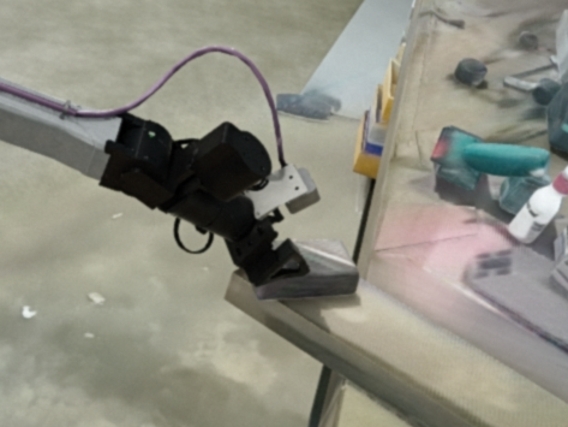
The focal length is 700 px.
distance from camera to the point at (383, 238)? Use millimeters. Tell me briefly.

Around 1138 mm.

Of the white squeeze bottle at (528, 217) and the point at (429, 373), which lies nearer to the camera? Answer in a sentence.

The point at (429, 373) is closer.

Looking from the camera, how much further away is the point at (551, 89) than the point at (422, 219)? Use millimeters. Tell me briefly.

About 325 mm further away.

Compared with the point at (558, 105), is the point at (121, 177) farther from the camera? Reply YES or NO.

NO.

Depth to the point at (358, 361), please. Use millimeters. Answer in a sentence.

It's 913 mm away.

